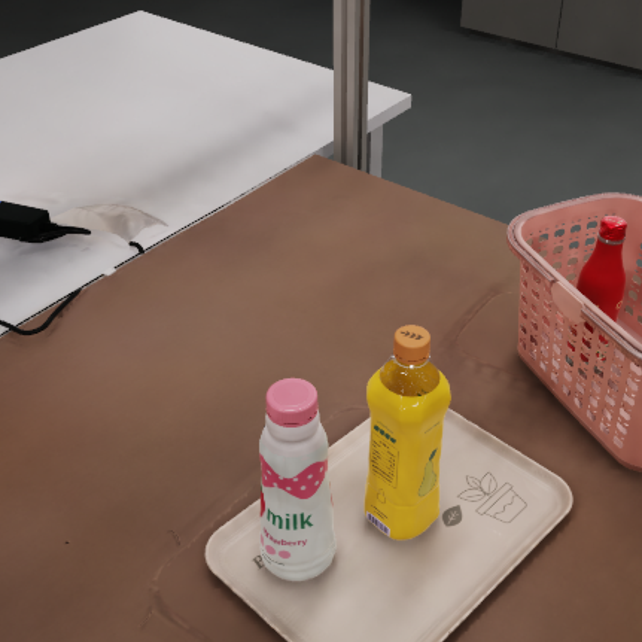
Operator: Tell which is farther away: the spot at pixel (510, 295) or the yellow drink bottle @ (401, 446).
Robot: the spot at pixel (510, 295)
Operator: Could you work out the distance between the white bottle @ (286, 468) and the yellow drink bottle @ (401, 446)? A rough figure will do.
Robot: 0.10m
Operator: What's the camera depth reading for the white bottle @ (286, 468)? A rough figure will do.
Robot: 0.71m
